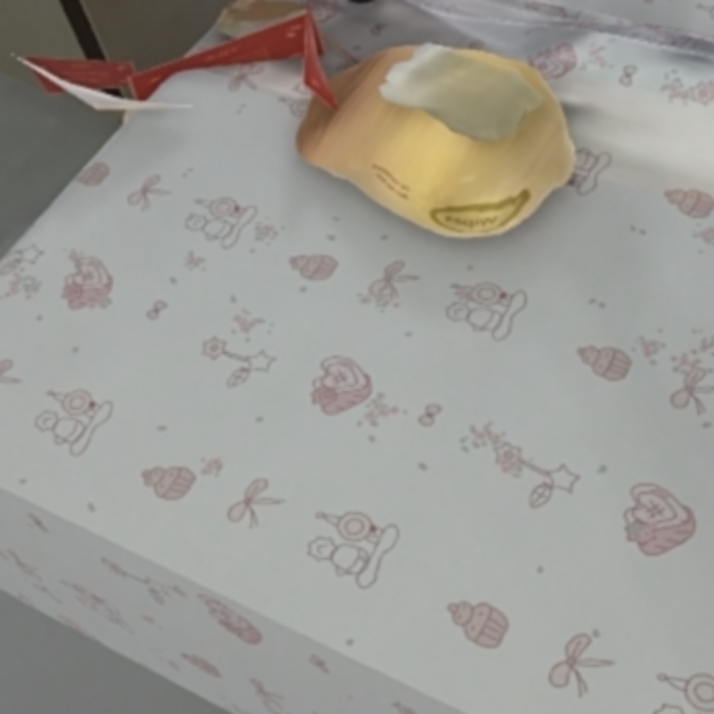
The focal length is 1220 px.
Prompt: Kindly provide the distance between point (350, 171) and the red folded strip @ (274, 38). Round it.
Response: 16cm

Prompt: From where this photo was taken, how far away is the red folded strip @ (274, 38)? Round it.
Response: 90cm

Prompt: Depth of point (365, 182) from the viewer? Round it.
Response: 80cm

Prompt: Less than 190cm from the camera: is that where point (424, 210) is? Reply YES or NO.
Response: YES

